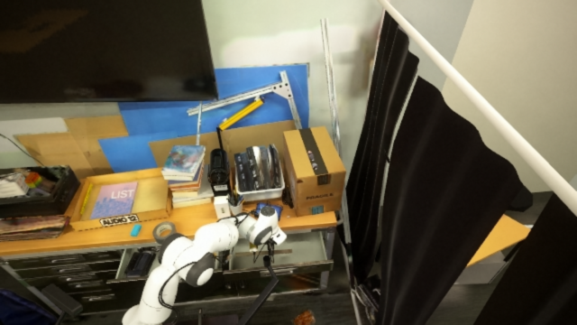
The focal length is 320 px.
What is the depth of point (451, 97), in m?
2.284
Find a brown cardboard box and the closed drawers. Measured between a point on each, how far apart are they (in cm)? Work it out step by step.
Brown cardboard box: pixel (310, 154), depth ≈ 167.7 cm
Closed drawers: pixel (113, 254), depth ≈ 173.7 cm
Offset in the image plane ≈ 120.4 cm
Depth offset = 173.7 - 167.7 = 6.0 cm
Total distance = √(offset in the image plane² + depth offset²) = √(120.4² + 6.0²) = 120.5 cm
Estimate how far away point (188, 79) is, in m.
1.765
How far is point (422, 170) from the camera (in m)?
1.144
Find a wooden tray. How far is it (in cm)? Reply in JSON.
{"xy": [153, 185], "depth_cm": 195.8}
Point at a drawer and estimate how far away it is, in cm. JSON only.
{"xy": [39, 283], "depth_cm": 183.4}
